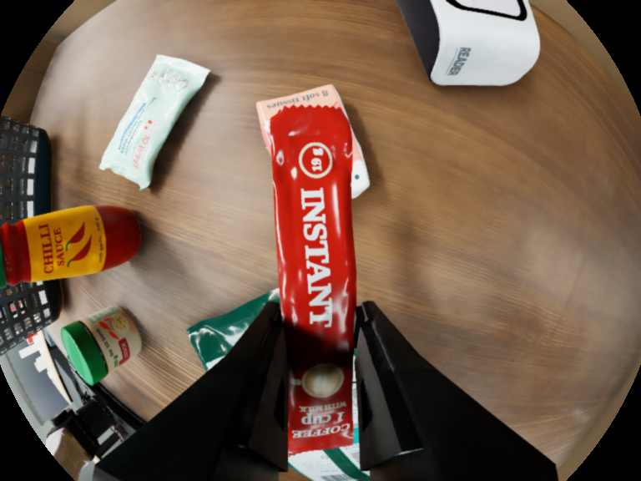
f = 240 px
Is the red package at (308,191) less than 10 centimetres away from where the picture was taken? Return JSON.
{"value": true}
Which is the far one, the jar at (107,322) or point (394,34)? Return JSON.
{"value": "jar at (107,322)"}
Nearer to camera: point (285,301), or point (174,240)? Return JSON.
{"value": "point (285,301)"}
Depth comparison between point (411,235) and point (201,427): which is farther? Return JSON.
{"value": "point (411,235)"}
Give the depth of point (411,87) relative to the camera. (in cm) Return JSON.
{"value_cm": 14.1}
